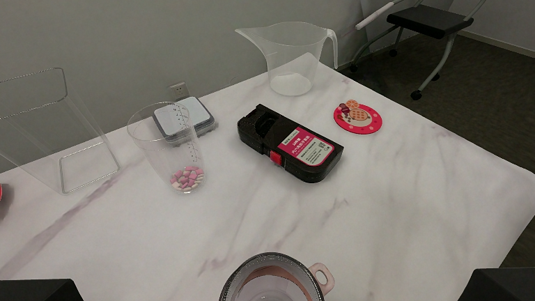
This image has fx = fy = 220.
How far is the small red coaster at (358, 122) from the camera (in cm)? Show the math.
Real span ≈ 11.3 cm
Edges: (335, 109), (379, 128)
Apparent span = sqrt((379 - 335)^2 + (128 - 109)^2) = 48 px
Distance = focal length * real span / apparent span = 220 * 11.3 / 48 = 51.8 cm
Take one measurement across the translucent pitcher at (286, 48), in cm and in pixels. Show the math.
Real span ≈ 19.9 cm
Edges: (283, 22), (294, 95)
Apparent span = sqrt((294 - 283)^2 + (95 - 22)^2) = 74 px
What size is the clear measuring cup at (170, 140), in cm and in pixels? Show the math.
Real span ≈ 16.1 cm
Edges: (147, 105), (201, 186)
Apparent span = sqrt((201 - 147)^2 + (186 - 105)^2) = 97 px
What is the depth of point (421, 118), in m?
0.541
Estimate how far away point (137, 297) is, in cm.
30.3
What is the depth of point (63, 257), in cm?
33.8
